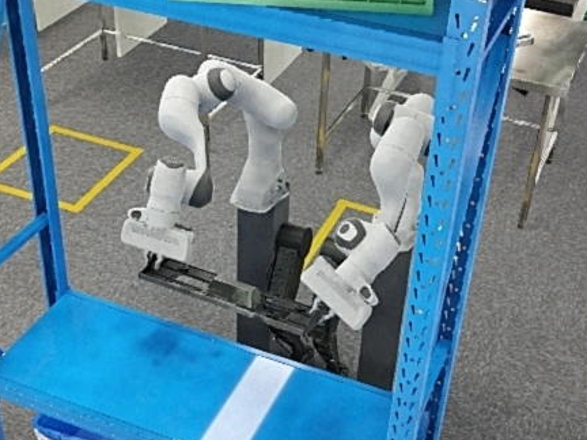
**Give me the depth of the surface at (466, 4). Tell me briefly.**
The camera is separated from the surface at (466, 4) by 1.43m.

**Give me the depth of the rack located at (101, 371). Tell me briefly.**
The camera is separated from the rack located at (101, 371) by 2.53m.

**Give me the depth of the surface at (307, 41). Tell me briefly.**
The camera is separated from the surface at (307, 41) by 1.57m.

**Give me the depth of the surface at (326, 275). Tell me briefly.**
The camera is separated from the surface at (326, 275) by 2.38m.

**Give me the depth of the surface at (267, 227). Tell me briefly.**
The camera is separated from the surface at (267, 227) by 3.29m.

